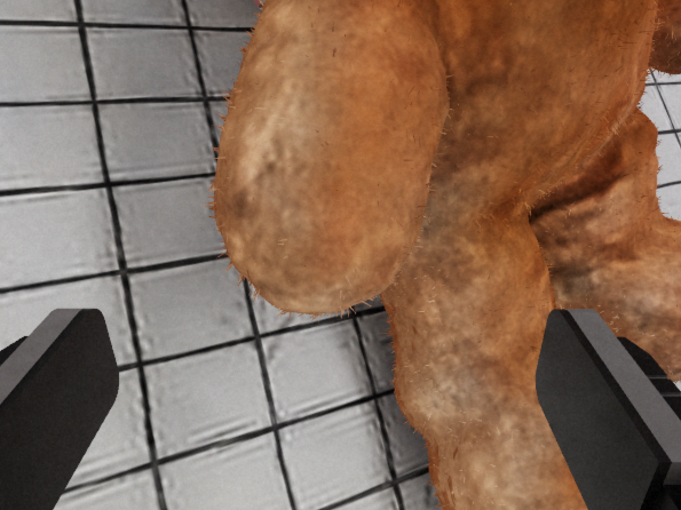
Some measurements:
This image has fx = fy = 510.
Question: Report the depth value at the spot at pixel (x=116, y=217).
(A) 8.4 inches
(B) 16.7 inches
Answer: (A)

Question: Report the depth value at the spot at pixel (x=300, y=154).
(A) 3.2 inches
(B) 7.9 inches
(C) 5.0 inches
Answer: (C)

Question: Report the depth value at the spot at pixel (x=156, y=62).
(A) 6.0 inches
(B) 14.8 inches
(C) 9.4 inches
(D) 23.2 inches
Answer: (C)

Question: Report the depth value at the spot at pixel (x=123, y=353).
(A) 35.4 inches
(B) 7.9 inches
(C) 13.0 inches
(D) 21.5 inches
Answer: (B)

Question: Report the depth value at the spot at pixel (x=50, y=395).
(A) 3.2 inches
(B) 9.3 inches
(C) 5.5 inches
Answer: (A)

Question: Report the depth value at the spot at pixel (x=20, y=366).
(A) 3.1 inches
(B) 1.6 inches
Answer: (A)

